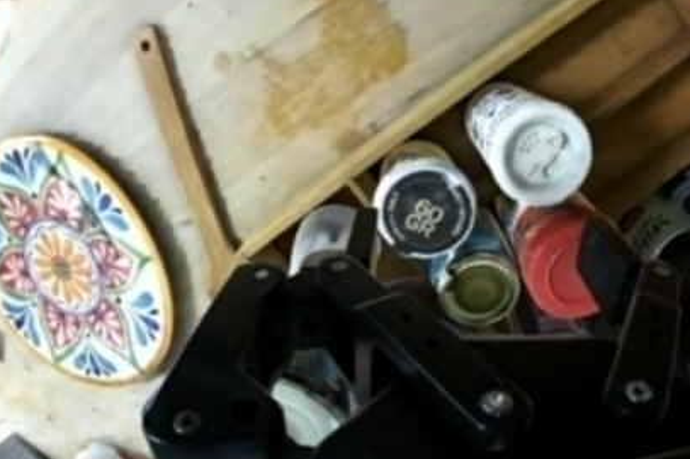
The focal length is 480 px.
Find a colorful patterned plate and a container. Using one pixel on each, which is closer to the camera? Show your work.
Colorful patterned plate: at (80, 288), depth ≈ 38.0 cm
Container: at (558, 164), depth ≈ 21.6 cm
Compare the depths: 21.6 < 38.0
Closer to the camera: container
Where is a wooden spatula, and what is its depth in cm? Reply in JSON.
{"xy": [167, 102], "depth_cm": 32.8}
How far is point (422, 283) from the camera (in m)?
0.34
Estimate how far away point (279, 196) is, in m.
0.35
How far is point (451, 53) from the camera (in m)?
0.32
